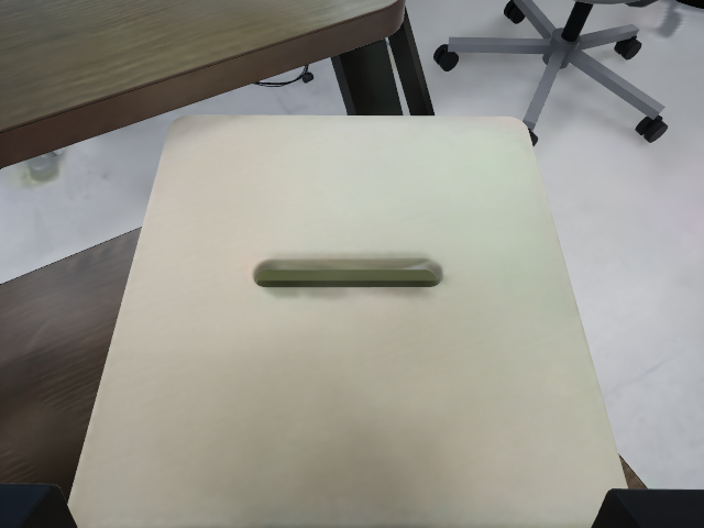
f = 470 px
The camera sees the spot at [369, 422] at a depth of 13.0 cm.
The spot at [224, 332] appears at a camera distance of 14.3 cm.
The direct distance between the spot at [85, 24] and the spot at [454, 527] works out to 22.6 cm.
